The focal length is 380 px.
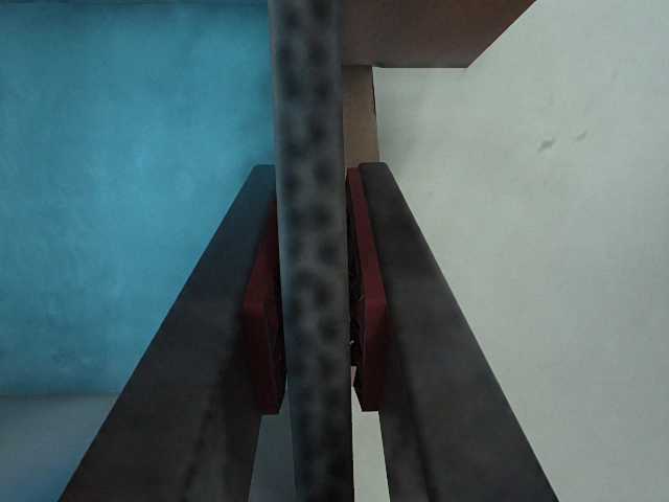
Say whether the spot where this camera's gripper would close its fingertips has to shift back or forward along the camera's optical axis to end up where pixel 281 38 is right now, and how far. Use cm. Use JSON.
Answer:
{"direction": "back", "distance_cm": 3.9}

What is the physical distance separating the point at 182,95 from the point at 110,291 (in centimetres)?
5.1

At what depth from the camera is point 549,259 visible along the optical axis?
17.1 centimetres

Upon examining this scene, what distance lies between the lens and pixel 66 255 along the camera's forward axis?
9.4 centimetres

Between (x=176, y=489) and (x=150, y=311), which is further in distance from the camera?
(x=150, y=311)

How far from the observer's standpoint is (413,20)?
94 millimetres

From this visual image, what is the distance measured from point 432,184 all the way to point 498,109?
0.138 feet

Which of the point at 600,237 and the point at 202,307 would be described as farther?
the point at 600,237

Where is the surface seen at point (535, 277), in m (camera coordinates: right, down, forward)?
(0.091, 0.012, 0.172)

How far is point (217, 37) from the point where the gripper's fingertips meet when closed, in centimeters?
5.1

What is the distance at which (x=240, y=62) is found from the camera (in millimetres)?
90

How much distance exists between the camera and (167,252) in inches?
3.73

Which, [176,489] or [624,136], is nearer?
[176,489]

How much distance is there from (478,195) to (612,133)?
0.063 metres

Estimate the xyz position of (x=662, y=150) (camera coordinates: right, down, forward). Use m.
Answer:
(0.143, -0.044, 0.166)

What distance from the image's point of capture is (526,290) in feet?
0.566

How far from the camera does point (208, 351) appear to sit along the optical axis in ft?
0.099

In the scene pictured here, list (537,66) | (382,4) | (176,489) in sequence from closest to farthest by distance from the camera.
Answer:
1. (176,489)
2. (382,4)
3. (537,66)

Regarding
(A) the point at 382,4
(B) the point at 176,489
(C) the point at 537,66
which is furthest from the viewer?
(C) the point at 537,66

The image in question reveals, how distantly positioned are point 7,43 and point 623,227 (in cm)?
22.4

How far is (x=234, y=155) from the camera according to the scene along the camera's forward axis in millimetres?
92

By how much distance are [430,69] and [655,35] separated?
9.6 cm

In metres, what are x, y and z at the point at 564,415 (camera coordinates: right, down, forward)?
(0.109, 0.078, 0.180)

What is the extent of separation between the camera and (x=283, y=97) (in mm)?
36

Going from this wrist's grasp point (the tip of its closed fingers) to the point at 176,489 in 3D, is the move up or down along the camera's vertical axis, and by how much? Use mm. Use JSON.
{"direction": "down", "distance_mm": 22}

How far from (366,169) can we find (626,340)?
17.9cm

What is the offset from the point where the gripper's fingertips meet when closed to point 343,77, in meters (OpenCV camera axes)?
(0.005, -0.049, 0.051)
